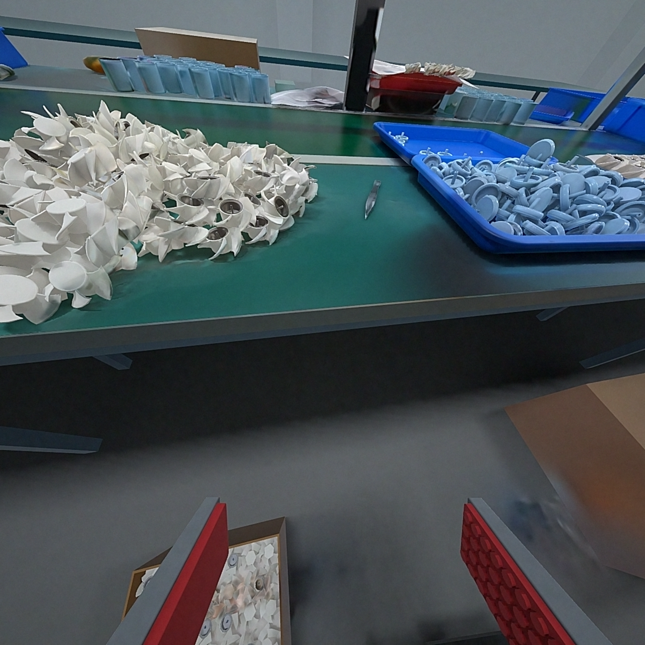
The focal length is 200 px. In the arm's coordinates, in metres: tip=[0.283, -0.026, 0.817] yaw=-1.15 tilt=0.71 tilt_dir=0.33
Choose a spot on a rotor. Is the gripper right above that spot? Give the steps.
Rotor: at (291, 180)
Where the gripper would land: (307, 467)
Error right in the image ≈ -0.045 m
Error up in the image ≈ 0.276 m
Image right, in the arm's axes = (cos(yaw), sin(yaw)) = (cos(-1.15), sin(-1.15)) = (0.408, -0.913)
Image up, in the arm's axes = (-sin(yaw), cos(yaw)) = (0.913, 0.408)
Move = error right × image right + error up × image up = -0.045 × (0.408, -0.913) + 0.276 × (0.913, 0.408) = (0.234, 0.154) m
Goal = tip + move = (0.283, -0.026) + (0.234, 0.154) = (0.517, 0.128) m
Distance to move = √(0.234² + 0.154²) = 0.280 m
Lined up (within 0.02 m)? 0.280 ≥ 0.02, so no
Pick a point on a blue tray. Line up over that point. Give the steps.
Blue tray: at (604, 243)
Where the gripper would land: (307, 467)
Error right in the image ≈ 0.318 m
Error up in the image ≈ 0.219 m
Image right, in the arm's axes = (cos(yaw), sin(yaw)) = (cos(-1.15), sin(-1.15)) = (0.408, -0.913)
Image up, in the arm's axes = (-sin(yaw), cos(yaw)) = (0.913, 0.408)
Move = error right × image right + error up × image up = 0.318 × (0.408, -0.913) + 0.219 × (0.913, 0.408) = (0.330, -0.201) m
Goal = tip + move = (0.283, -0.026) + (0.330, -0.201) = (0.613, -0.227) m
Distance to move = √(0.330² + (-0.201)²) = 0.386 m
Lined up to begin with (within 0.02 m)? 0.386 ≥ 0.02, so no
